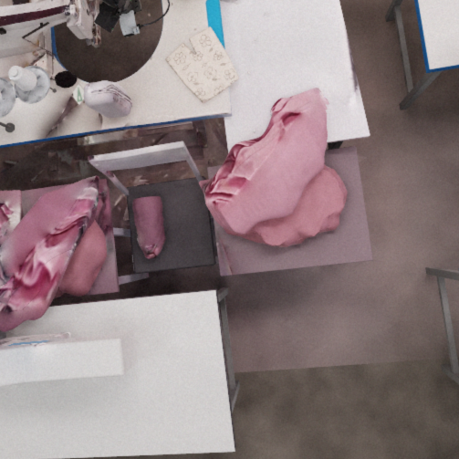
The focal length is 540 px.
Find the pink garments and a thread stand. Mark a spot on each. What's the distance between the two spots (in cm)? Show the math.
Pink garments: pixel (34, 289), depth ~ 196.5 cm
Thread stand: pixel (8, 94), depth ~ 184.2 cm
Gap in the image plane ~ 69.1 cm
Depth gap = 196.5 - 184.2 = 12.3 cm
Straight-line distance = sqrt(gap in the image plane**2 + depth gap**2) = sqrt(69.1**2 + 12.3**2) = 70.2 cm
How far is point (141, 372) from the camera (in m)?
1.961
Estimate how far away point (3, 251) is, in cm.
201.6
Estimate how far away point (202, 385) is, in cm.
191.3
